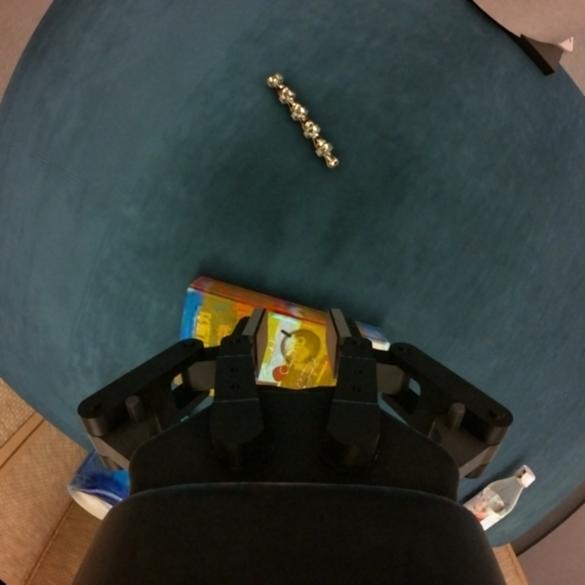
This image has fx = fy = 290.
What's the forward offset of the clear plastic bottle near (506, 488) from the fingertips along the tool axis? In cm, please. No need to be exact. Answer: 3 centimetres
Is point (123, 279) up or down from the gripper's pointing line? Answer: Up
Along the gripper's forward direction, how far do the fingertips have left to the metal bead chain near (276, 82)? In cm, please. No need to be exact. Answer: 6 centimetres
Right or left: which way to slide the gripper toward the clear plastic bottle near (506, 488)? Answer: Right
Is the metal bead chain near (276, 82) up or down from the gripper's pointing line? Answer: Up
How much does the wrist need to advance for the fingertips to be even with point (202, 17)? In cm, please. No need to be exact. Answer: 7 centimetres
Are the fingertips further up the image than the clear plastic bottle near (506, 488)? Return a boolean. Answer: True
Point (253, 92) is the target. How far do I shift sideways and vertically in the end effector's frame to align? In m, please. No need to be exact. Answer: 0.03 metres to the left, then 0.15 metres up
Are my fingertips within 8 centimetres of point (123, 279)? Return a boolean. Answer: False
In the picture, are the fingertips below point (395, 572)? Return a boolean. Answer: False
